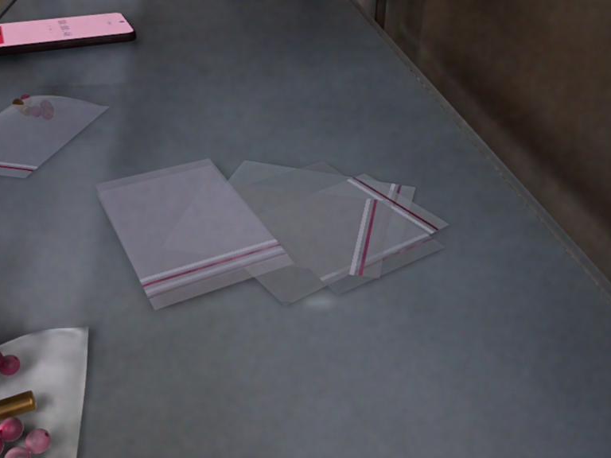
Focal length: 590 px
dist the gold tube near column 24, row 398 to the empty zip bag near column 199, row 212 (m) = 0.132
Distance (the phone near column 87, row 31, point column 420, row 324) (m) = 0.454
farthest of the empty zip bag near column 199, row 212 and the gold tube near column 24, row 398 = empty zip bag
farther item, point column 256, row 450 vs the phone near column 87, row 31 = phone near column 87, row 31
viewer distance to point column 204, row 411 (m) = 0.218
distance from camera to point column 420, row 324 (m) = 0.257
